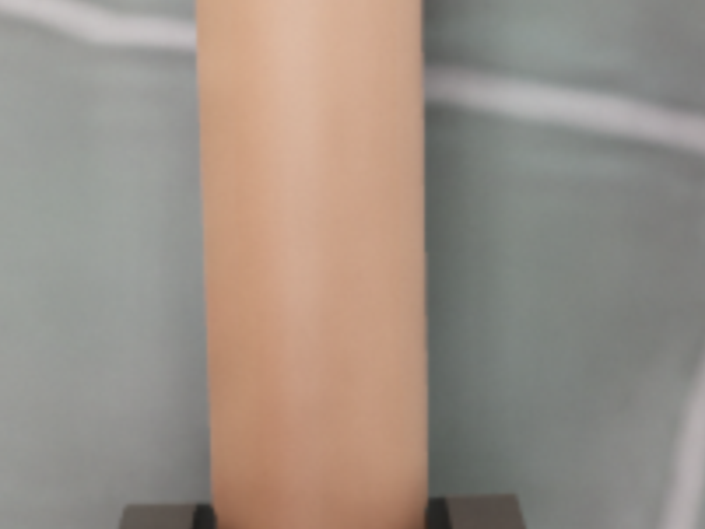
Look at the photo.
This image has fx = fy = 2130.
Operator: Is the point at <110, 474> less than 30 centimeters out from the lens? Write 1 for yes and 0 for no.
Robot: 1
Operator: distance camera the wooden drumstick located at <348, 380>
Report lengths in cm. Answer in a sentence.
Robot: Measured from the camera, the wooden drumstick located at <348, 380> is 14.1 centimeters away.
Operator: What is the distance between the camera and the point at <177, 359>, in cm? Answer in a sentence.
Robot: Relative to the camera, the point at <177, 359> sits at a depth of 17.6 centimeters.
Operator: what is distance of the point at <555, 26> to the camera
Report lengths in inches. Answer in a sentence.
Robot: The distance between the lens and the point at <555, 26> is 6.8 inches.
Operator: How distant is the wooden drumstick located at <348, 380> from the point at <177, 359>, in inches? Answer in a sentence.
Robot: Measured in 3D, the distance from the point at <177, 359> to the wooden drumstick located at <348, 380> is 1.5 inches.
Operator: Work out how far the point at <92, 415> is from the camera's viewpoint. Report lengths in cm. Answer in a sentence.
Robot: The z-distance from the camera to the point at <92, 415> is 17.7 centimeters.
